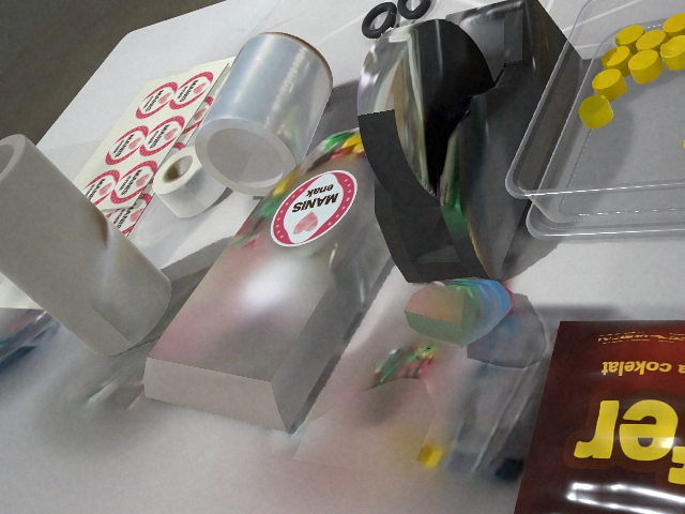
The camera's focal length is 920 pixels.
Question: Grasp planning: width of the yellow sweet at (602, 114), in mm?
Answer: 17

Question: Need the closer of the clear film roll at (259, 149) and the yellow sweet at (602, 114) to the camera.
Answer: yellow sweet

